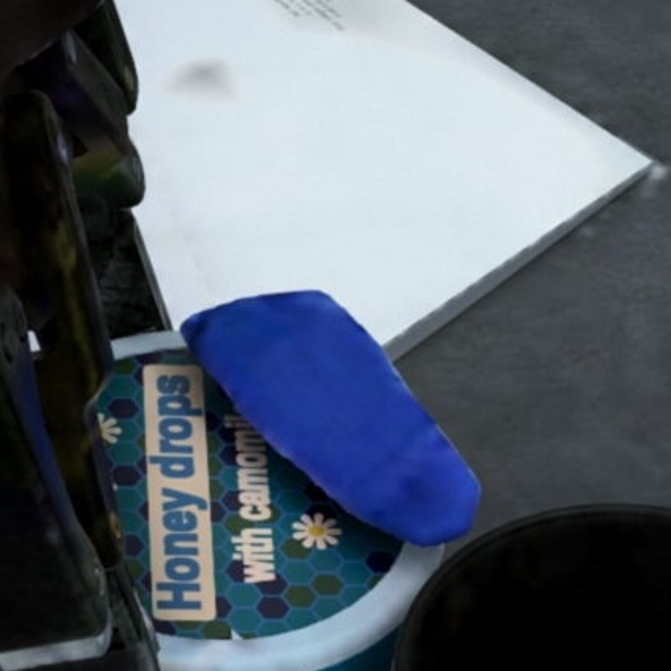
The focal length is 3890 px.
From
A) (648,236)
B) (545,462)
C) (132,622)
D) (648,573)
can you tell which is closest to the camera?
(132,622)

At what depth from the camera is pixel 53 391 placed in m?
0.571

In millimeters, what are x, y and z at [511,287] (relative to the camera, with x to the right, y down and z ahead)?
(38, -10, 845)

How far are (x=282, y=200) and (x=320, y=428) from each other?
0.742 ft

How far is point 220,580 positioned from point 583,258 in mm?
255

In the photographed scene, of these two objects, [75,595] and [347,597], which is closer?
[75,595]

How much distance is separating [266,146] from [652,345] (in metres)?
0.098

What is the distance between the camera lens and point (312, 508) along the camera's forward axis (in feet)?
2.068

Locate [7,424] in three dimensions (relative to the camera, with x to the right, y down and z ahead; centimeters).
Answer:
(-4.5, 1.2, 52.9)

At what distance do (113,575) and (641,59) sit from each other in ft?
1.160

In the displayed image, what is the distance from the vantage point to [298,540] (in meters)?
0.625

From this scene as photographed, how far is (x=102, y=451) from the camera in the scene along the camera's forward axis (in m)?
0.580

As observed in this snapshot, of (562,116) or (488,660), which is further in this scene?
(562,116)

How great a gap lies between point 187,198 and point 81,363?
28.2 cm

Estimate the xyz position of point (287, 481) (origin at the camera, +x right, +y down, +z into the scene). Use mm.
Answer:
(-8, 24, 634)

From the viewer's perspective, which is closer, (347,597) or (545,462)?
(347,597)

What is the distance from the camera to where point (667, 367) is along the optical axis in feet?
2.736

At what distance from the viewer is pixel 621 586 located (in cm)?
63.8

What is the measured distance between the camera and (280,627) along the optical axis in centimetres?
61.1

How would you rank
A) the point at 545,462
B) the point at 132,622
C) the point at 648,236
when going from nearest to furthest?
the point at 132,622
the point at 545,462
the point at 648,236

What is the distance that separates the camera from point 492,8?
0.915 m

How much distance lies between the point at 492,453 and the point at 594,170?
0.094 m

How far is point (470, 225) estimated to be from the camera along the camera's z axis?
854 millimetres
